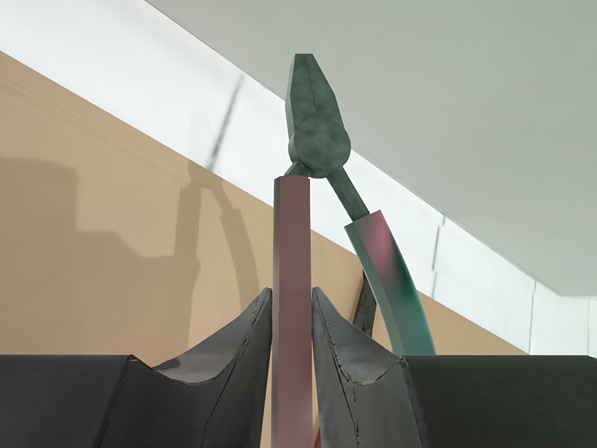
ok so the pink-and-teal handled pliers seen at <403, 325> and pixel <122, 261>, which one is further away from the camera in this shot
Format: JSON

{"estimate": "pixel <122, 261>"}

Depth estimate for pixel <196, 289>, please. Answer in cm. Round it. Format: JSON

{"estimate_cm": 26}

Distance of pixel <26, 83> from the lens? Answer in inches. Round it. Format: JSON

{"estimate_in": 8}

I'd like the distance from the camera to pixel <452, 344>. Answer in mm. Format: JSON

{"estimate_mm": 453}

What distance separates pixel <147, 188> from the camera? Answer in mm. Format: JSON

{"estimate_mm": 242}

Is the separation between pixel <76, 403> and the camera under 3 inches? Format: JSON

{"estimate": true}

